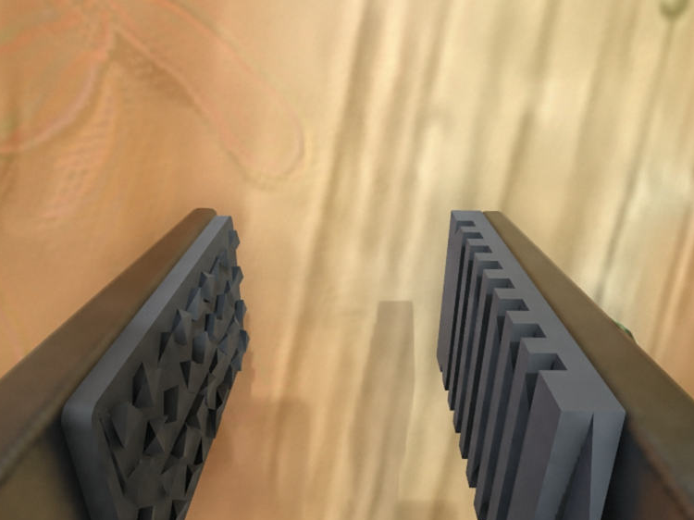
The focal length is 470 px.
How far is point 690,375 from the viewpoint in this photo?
0.113 m

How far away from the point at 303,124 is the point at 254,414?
0.067 m

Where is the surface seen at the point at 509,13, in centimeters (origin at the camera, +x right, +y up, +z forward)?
(3.5, 5.3, 10.1)

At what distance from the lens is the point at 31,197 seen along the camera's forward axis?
101 millimetres

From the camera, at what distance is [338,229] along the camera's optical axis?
0.105m

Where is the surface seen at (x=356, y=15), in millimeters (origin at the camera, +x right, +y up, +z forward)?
(2, 52, 100)

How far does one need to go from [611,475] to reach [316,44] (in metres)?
0.094

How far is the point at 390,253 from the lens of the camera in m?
0.106

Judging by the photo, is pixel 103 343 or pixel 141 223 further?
pixel 141 223

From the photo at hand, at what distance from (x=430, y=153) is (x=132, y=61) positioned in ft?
0.216

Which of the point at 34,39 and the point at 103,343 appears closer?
the point at 103,343

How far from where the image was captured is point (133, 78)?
0.099 metres

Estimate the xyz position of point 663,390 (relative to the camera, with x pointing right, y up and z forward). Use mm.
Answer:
(21, -9, 31)

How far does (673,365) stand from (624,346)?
9.7 centimetres

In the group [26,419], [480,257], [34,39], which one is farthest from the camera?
[34,39]

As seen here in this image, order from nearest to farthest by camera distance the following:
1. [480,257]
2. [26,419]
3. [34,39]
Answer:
[26,419] → [480,257] → [34,39]

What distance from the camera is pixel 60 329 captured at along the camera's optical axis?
0.038 metres

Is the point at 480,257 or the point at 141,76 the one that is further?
the point at 141,76

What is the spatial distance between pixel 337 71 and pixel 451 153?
0.099 ft

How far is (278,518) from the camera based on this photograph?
0.113 metres

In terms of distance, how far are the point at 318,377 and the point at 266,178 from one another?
0.046 m

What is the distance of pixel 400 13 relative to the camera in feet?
0.328

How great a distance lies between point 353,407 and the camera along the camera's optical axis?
0.110 m
